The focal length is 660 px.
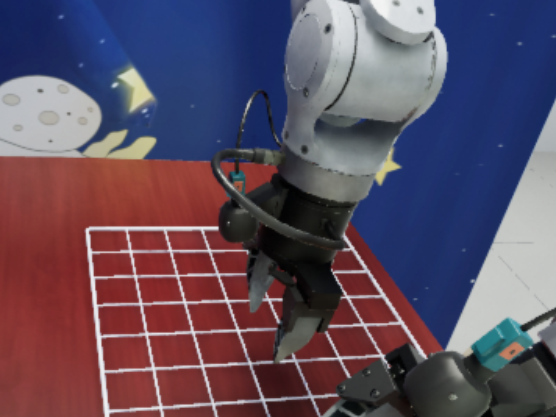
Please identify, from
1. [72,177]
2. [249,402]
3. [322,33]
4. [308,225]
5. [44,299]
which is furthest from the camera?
[72,177]

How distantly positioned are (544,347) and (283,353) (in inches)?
10.73

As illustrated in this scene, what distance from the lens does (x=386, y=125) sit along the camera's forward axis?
517 mm

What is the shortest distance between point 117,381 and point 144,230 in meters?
0.268

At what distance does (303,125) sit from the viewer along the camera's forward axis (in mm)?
481

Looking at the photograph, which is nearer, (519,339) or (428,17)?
(519,339)

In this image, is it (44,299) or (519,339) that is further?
(44,299)

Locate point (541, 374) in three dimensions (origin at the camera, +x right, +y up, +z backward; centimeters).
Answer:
(11.6, -7.4, -30.5)

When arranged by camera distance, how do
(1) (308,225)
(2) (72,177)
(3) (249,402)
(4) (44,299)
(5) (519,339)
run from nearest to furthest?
(5) (519,339), (1) (308,225), (3) (249,402), (4) (44,299), (2) (72,177)

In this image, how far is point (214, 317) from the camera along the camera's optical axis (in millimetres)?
728

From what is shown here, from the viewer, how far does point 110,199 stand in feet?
2.946

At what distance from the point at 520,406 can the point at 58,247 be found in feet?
2.016

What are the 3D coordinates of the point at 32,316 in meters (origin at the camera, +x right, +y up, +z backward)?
(-0.258, -0.113, -0.671)

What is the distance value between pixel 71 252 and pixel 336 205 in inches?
15.87

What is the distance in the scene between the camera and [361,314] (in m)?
0.786

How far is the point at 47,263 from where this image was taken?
75.1 cm

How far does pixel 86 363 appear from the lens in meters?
0.631

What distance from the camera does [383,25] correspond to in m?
0.441

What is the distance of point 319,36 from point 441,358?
24.2 cm

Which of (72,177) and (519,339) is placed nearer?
(519,339)

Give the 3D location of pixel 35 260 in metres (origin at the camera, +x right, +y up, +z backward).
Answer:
(-0.285, -0.060, -0.752)

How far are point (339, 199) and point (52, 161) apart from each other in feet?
1.958

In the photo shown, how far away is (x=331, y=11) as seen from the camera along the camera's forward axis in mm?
443
